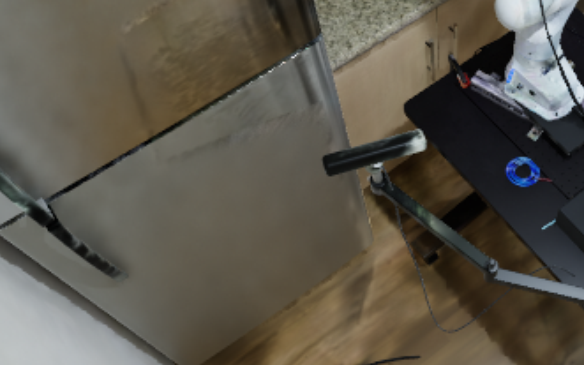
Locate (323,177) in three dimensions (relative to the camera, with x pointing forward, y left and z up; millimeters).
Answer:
(2059, -92, 15)

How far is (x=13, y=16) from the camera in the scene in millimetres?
1188

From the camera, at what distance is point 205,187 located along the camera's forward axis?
5.863 ft

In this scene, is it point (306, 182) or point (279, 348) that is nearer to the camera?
point (306, 182)

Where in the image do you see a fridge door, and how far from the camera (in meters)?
[0, 50], 1.223 meters

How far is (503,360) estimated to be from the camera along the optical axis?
2419 millimetres

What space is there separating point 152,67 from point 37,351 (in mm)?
545

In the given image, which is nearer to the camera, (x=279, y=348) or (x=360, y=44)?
(x=360, y=44)

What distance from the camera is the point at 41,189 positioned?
150.7 centimetres

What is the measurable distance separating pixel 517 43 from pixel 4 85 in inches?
43.85

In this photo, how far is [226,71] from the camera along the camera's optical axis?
4.995ft

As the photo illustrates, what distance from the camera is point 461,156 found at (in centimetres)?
189.8

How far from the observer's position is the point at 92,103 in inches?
55.19

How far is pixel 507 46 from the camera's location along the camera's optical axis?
79.07 inches

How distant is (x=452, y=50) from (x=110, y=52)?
129.0 centimetres

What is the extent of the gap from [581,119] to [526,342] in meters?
0.95

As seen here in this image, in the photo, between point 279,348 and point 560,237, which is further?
point 279,348

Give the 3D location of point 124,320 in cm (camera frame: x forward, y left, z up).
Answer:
(205.2, 41.7, -35.3)
